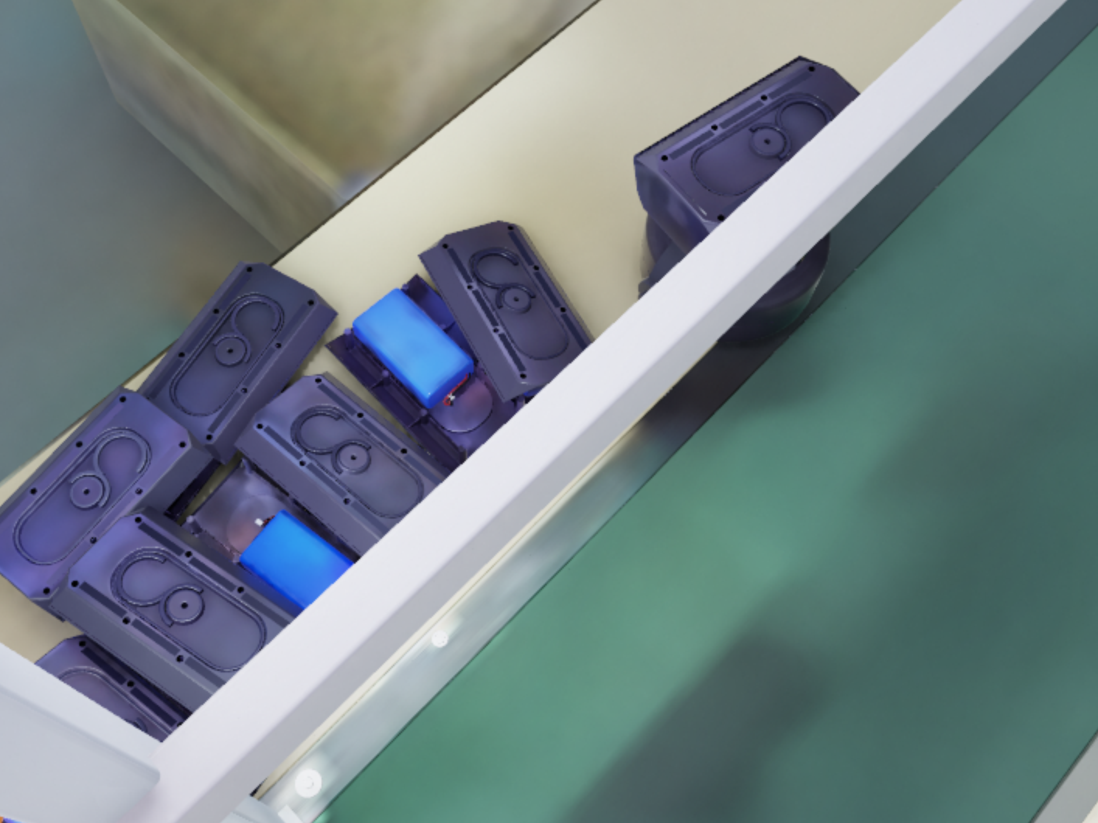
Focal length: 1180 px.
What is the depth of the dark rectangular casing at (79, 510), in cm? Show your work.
Actual size ≈ 17.2 cm
Endpoints: (12, 584), (168, 414)
Size in pixels = √((168 - 12)² + (584 - 414)²) = 231 px
Depth = focal length · actual size / size in pixels = 1180 · 17.2 / 231 = 87.9 cm
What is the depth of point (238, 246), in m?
1.986
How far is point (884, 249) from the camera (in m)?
1.084
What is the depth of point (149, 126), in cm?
206.4
